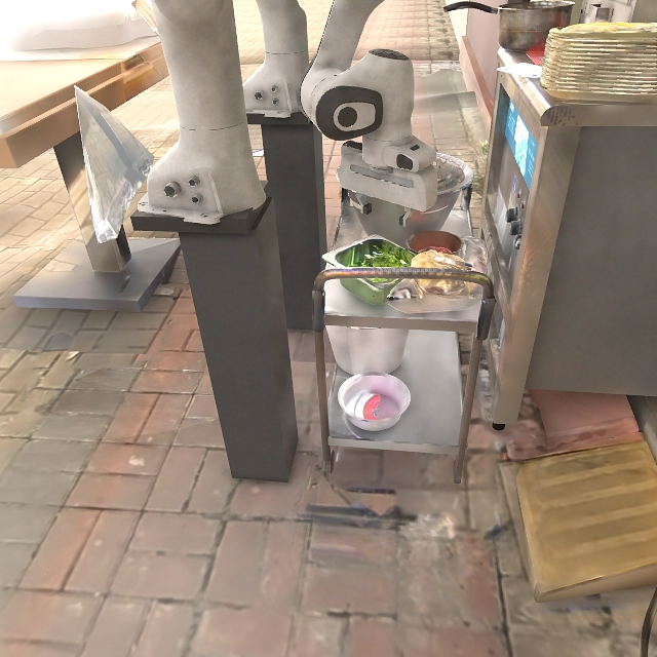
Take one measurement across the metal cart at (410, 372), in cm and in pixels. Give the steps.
Actual size ≈ 32.4 cm
Edge pixels: (316, 365), (477, 377)
Size in pixels = √((477 - 316)² + (377 - 365)²) = 161 px
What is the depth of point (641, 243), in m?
1.043
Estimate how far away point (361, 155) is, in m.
1.016
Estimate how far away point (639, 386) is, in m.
1.240
